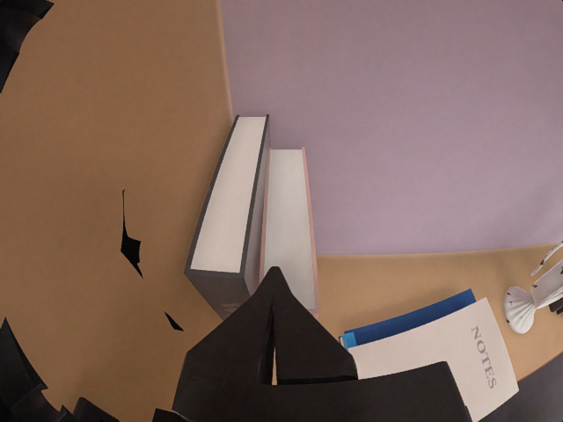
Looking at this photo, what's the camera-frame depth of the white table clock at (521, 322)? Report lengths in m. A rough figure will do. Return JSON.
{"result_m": 0.27}
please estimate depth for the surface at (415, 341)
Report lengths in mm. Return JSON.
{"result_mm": 243}
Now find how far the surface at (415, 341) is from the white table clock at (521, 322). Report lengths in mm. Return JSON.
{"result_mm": 309}
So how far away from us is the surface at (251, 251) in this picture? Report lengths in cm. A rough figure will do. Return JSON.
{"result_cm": 13}
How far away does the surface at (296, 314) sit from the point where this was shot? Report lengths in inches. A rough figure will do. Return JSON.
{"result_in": 3}
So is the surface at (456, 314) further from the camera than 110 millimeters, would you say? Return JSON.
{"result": true}
